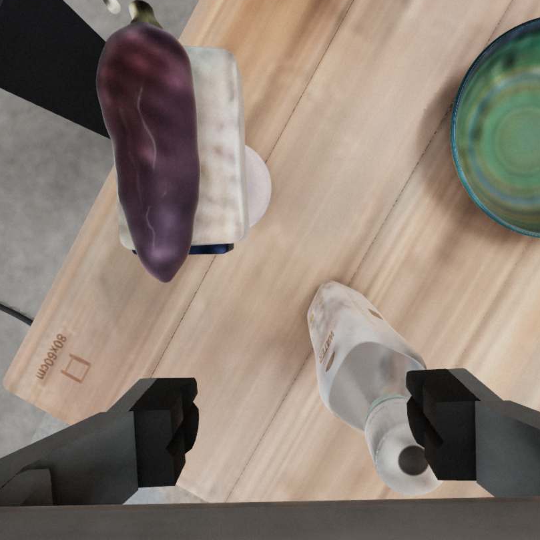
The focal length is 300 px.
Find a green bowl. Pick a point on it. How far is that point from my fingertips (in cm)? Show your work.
Where the fingertips would meet: at (301, 395), depth ≈ 8.4 cm
Green bowl: at (537, 130), depth ≈ 31.7 cm
Forward = object depth − fingertip depth = 31.7 − 8.4 = 23.3 cm
Right of the fingertips ≈ 26.5 cm
Down from the fingertips ≈ -15.8 cm
Total distance = √(forward² + right² + down²) = √(23.3² + 26.5² + (-15.8)²) = 38.7 cm
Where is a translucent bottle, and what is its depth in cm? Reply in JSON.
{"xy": [341, 330], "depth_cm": 19.4}
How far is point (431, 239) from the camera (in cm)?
33.3
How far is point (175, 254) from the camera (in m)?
0.152
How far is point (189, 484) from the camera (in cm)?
34.9
